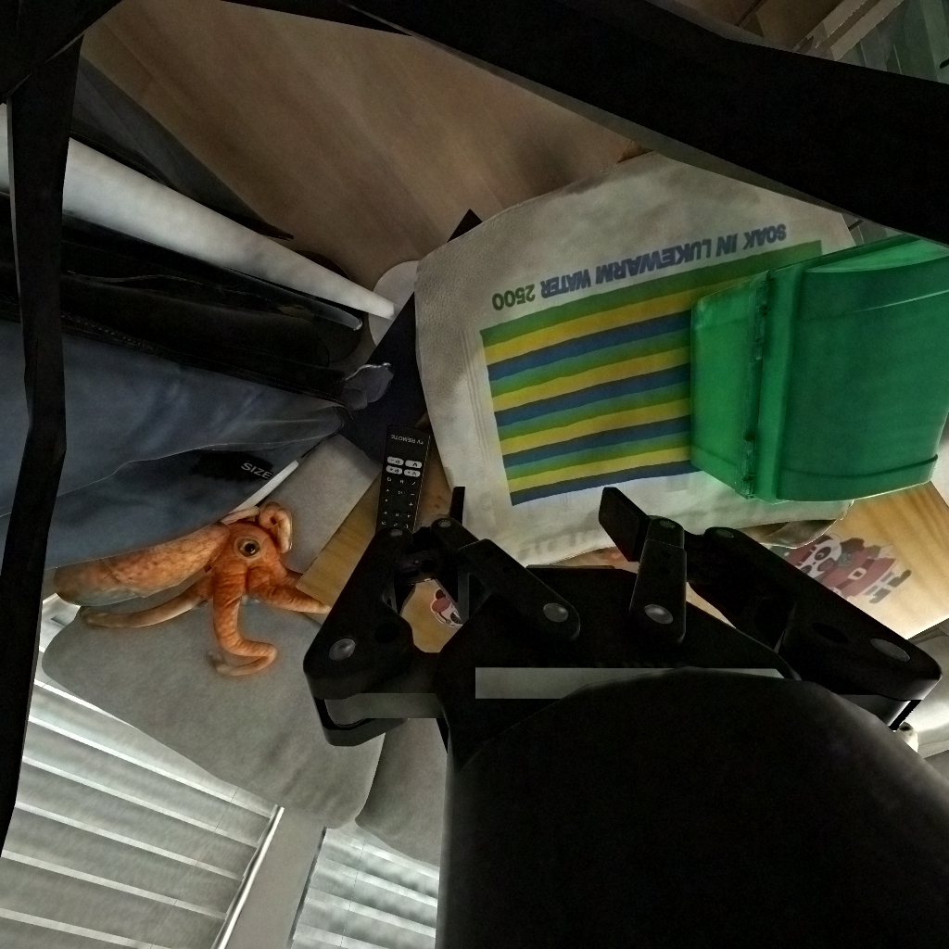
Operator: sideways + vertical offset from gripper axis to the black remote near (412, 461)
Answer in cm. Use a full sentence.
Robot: The sideways and vertical offset from the gripper's axis to the black remote near (412, 461) is 8.6 centimetres to the left and 1.0 centimetres down.
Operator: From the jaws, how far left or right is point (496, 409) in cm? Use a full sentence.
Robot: In the left-right direction, point (496, 409) is displaced from the claw by 1.4 centimetres to the left.
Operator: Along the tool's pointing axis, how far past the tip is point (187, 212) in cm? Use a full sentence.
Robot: Moving straight along its axis, the tool tip reaches the level of point (187, 212) after 11.2 centimetres.
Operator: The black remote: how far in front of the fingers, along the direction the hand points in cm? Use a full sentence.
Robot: The approach-axis offset between the TCP and the black remote is 8.8 centimetres.
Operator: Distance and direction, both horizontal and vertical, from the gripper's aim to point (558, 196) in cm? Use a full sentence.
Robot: To point right at point (558, 196), I need to shift 2.3 centimetres to the right and 17.3 centimetres up.
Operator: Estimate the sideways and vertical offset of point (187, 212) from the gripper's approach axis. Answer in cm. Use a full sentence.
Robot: The sideways and vertical offset from the gripper's axis to point (187, 212) is 23.9 centimetres to the left and 17.1 centimetres up.
